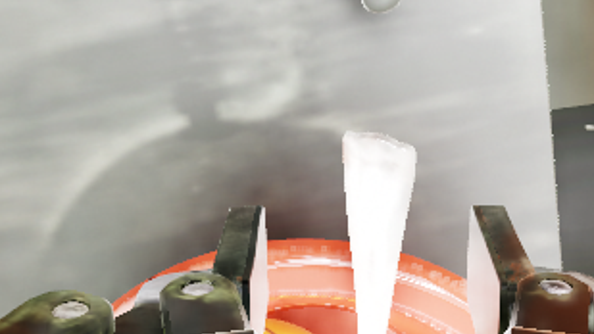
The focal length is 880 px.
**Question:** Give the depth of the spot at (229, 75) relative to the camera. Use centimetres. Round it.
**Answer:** 29 cm

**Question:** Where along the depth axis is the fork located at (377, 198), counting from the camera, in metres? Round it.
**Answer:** 0.22 m

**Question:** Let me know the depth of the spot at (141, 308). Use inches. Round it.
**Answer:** 6 in

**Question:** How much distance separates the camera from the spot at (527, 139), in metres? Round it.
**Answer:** 0.29 m

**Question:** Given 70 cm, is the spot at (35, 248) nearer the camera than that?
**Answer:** Yep

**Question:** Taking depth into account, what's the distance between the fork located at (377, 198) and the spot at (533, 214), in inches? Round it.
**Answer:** 4 in

